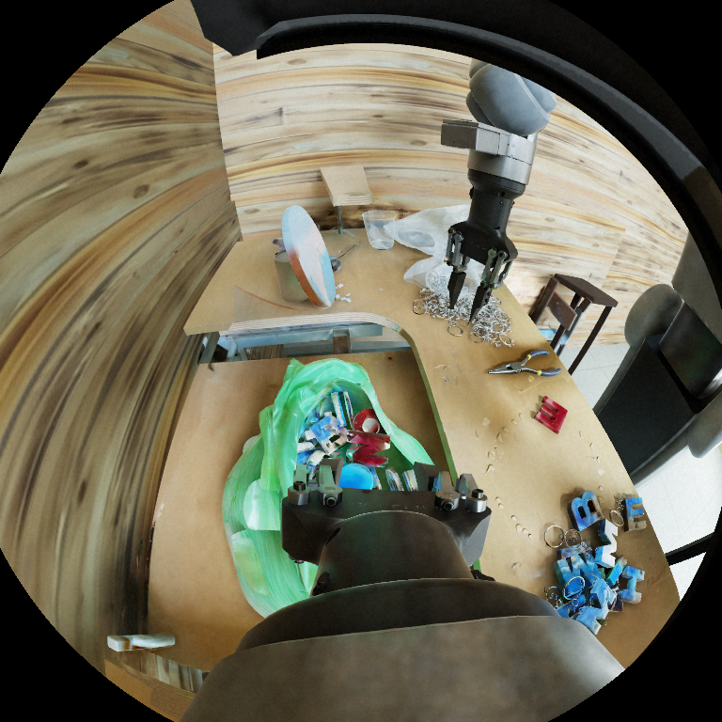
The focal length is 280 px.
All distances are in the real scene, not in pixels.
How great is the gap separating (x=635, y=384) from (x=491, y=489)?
1.163ft

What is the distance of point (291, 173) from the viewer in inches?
28.01

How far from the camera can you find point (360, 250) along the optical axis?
0.61 meters

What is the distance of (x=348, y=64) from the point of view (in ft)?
1.54

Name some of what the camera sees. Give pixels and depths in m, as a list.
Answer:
- clear plastic cup (384, 228): 0.575 m
- red letter pendant (381, 439): 0.297 m
- painted round disc (315, 272): 0.398 m

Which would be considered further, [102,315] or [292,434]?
[102,315]

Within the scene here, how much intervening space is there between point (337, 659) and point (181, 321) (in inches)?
23.18

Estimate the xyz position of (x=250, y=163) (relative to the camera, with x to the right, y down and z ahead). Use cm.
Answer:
(-33.9, -60.7, 66.3)

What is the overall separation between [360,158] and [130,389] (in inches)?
32.93

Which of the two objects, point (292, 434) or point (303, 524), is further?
point (292, 434)

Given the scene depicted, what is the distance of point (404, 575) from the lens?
0.05 metres

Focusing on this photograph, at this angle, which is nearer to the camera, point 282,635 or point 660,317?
point 282,635

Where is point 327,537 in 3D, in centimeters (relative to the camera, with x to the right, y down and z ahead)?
(-1.2, 6.1, 8.4)

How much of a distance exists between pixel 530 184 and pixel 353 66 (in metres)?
0.73

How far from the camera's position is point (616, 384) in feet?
1.25

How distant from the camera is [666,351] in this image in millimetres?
239

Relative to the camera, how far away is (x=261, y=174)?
0.70 meters

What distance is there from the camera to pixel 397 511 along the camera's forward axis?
80 mm
